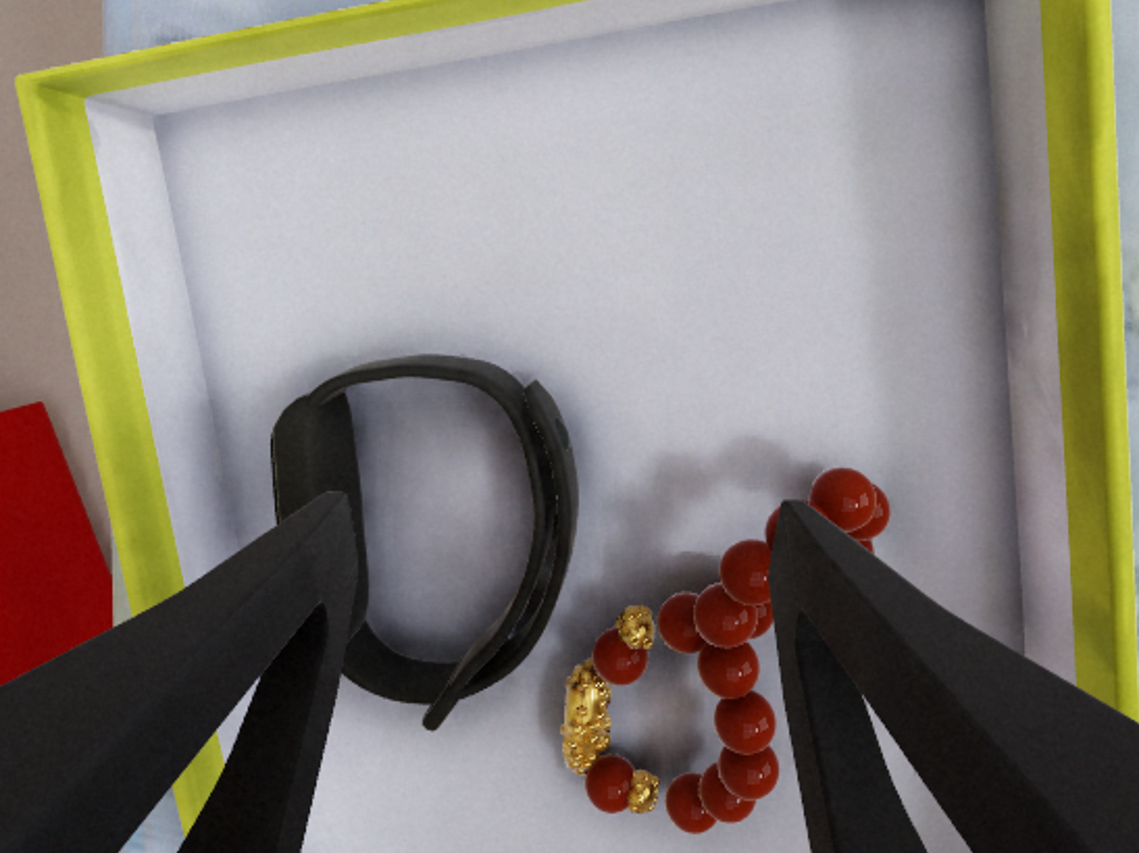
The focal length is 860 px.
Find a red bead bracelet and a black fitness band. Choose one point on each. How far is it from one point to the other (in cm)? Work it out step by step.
Red bead bracelet: at (731, 627), depth ≈ 13.9 cm
Black fitness band: at (311, 425), depth ≈ 15.4 cm
Gap across the image ≈ 7.9 cm
Depth gap = 15.4 − 13.9 = 1.5 cm
Straight-line distance = √(gap across the image² + depth gap²) = √(7.9² + 1.5²) = 8.0 cm
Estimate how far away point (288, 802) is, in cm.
9.5
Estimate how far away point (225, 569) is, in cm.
8.7
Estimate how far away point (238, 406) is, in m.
0.174
